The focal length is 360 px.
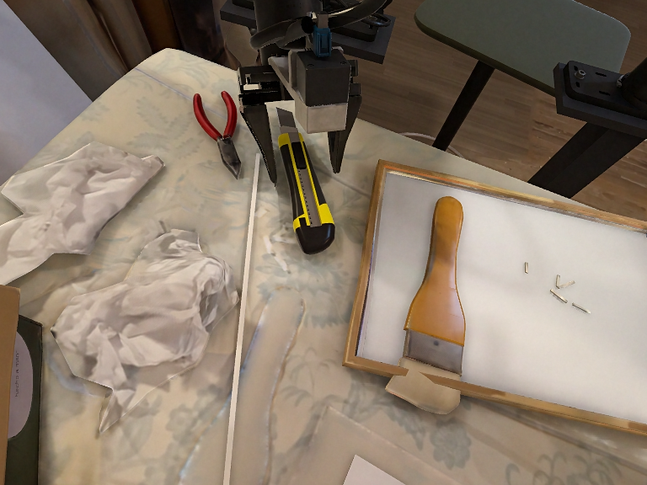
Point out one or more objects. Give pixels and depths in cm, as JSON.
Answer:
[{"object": "wooden framed white board", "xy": [351, 343], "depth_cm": 27.9}, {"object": "red pliers", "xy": [223, 146], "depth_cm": 36.6}, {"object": "crumpled white sheet", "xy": [65, 203], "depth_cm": 28.8}, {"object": "crumpled white tissue", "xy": [100, 338], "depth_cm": 25.7}, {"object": "flat brush", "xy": [425, 321], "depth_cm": 29.5}]

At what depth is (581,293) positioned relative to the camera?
332 mm

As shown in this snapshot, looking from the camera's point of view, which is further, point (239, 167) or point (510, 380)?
point (239, 167)

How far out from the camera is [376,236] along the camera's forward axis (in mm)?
331

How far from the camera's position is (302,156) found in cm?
35.8

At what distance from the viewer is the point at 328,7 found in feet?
1.523

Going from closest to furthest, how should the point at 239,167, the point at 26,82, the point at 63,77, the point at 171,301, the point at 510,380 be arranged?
the point at 171,301 < the point at 510,380 < the point at 239,167 < the point at 26,82 < the point at 63,77

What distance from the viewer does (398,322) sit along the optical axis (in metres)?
0.298

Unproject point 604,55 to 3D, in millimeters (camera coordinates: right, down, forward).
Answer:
(623, -415, 790)

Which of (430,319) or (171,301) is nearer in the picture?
(171,301)

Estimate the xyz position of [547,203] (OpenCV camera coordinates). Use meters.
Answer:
(0.232, -0.041, 0.370)

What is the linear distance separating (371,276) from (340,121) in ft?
0.438

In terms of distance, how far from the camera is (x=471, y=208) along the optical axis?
364mm

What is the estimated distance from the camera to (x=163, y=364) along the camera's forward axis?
26.6 cm

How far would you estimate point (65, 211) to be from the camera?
286 millimetres

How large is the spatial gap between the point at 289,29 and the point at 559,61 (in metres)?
0.780

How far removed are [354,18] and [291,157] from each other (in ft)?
0.503

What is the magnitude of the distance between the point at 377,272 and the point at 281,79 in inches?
6.94
